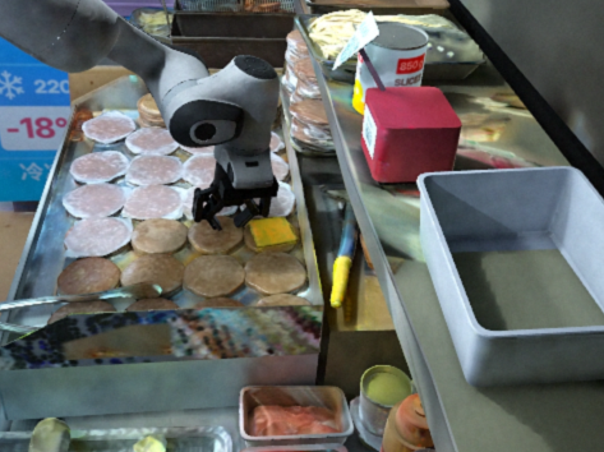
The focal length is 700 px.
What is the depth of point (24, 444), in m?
1.023
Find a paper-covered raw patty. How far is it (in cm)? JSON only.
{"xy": [157, 174], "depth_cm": 137.8}
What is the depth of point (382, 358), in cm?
109.2
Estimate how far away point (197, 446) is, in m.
1.050
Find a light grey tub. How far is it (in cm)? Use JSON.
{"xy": [468, 220], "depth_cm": 80.5}
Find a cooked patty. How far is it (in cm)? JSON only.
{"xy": [227, 243], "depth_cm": 121.6}
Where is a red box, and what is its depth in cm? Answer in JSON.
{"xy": [396, 147], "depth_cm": 85.8}
